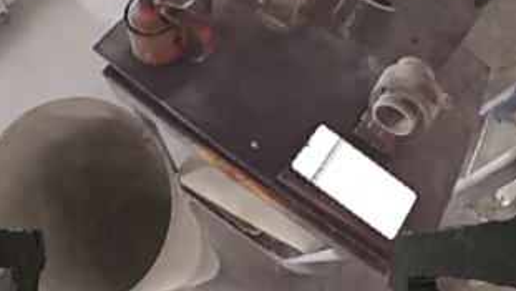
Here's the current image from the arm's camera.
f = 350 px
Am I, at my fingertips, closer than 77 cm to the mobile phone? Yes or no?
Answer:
Yes
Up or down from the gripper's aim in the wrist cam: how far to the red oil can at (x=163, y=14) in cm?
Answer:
up by 13.4
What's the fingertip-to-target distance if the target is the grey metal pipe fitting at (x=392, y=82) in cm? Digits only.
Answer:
32.2
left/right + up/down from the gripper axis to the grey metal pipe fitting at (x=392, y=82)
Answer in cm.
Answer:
right by 17.0 and up by 5.6
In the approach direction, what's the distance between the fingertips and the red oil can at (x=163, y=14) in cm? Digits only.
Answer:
31.2
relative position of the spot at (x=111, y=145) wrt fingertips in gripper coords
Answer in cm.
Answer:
left by 7.9, up by 0.7 and forward by 15.3
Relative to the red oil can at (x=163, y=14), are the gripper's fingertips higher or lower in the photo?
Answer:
Lower
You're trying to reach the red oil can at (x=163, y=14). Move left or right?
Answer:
left
